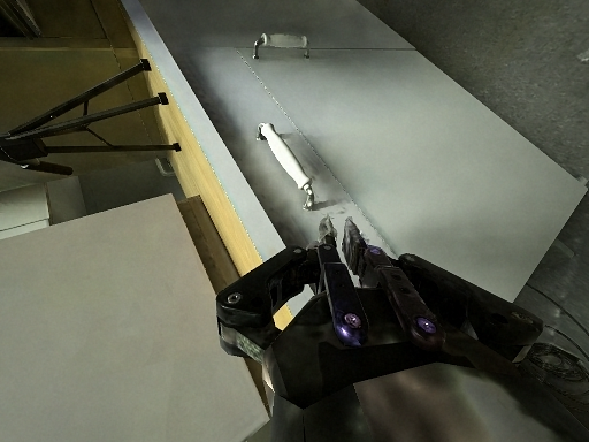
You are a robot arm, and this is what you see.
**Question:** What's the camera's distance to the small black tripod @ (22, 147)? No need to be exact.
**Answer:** Around 28 centimetres

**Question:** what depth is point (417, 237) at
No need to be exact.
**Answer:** Around 29 centimetres

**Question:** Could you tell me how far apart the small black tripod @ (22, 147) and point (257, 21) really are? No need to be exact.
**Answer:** Around 51 centimetres

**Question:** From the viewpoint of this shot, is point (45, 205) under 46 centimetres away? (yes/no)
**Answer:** No

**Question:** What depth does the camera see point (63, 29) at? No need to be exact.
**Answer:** Around 34 centimetres

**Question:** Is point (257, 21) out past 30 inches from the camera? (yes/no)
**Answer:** No

